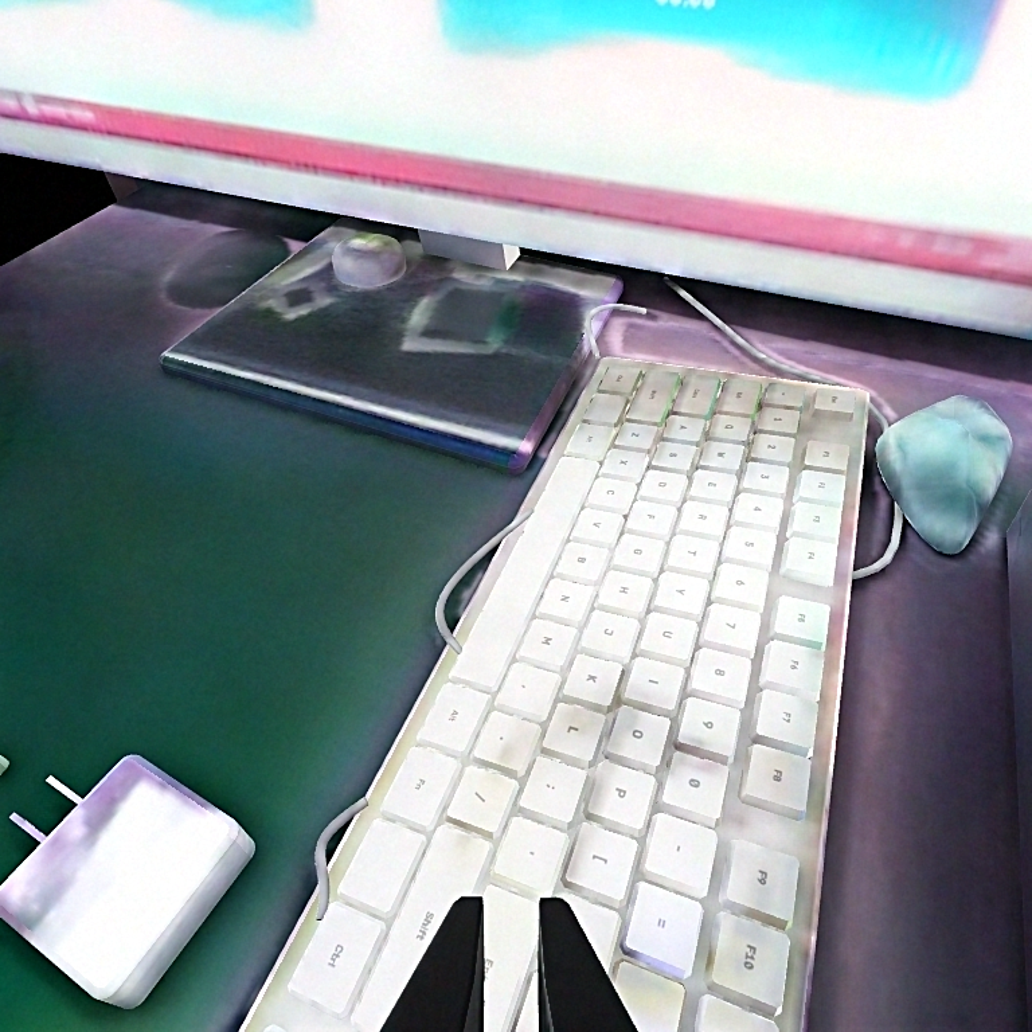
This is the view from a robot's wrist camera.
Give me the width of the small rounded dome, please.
1.6 inches
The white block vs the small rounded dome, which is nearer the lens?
The white block
